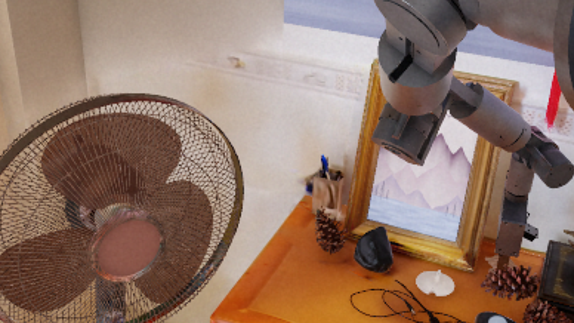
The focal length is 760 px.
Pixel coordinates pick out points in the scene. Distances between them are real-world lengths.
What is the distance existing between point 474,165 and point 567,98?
939 mm

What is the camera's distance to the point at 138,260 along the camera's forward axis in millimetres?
1189

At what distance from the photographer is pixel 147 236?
1.177 meters

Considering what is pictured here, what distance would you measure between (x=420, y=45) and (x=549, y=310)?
751 millimetres

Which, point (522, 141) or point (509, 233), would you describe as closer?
point (522, 141)

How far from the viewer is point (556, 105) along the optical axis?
148.4cm

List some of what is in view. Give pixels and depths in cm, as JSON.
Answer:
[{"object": "brown pine cone", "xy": [549, 322], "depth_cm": 140.0}, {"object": "black speaker", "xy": [380, 255], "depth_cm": 155.8}]

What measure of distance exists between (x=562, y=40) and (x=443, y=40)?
22.0cm

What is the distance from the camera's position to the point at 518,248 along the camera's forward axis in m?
1.484

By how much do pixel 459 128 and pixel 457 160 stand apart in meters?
0.067

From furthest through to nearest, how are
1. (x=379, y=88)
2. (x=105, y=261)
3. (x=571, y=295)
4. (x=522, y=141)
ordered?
(x=379, y=88) > (x=571, y=295) > (x=522, y=141) > (x=105, y=261)

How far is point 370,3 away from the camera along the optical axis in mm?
1565

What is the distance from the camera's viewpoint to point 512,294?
1.491 metres

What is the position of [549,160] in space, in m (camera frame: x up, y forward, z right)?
(0.002, 1.348, 0.452)

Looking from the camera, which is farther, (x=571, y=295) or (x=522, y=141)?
(x=571, y=295)

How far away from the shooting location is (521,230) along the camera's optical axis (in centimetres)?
145.7

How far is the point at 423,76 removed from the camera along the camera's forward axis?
957 mm

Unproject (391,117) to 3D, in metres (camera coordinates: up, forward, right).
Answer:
(0.068, 1.189, 0.161)
